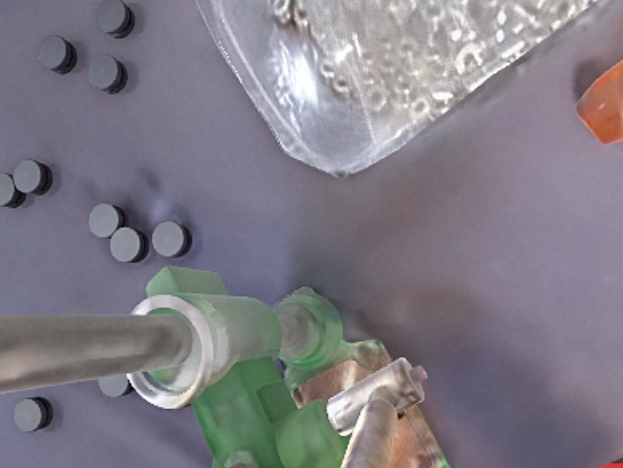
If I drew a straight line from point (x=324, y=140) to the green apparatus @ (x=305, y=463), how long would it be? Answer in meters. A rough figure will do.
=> approx. 0.30 meters
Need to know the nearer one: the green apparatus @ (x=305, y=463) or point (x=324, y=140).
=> the green apparatus @ (x=305, y=463)
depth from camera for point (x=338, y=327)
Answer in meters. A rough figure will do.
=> approx. 0.48 meters
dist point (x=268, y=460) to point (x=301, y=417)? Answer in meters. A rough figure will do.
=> approx. 0.03 meters
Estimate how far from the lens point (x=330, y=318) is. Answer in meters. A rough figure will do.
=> approx. 0.48 meters
